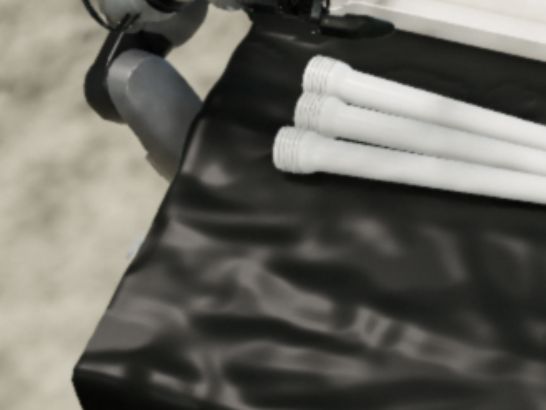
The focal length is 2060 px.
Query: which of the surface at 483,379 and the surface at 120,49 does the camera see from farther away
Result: the surface at 120,49
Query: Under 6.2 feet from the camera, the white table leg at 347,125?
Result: no
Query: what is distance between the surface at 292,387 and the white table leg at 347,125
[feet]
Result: 1.1 feet
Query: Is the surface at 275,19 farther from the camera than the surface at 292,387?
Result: yes
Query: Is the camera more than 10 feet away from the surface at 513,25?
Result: no
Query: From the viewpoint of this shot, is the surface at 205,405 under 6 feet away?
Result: no
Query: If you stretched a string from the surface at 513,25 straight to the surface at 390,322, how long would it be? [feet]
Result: 1.5 feet
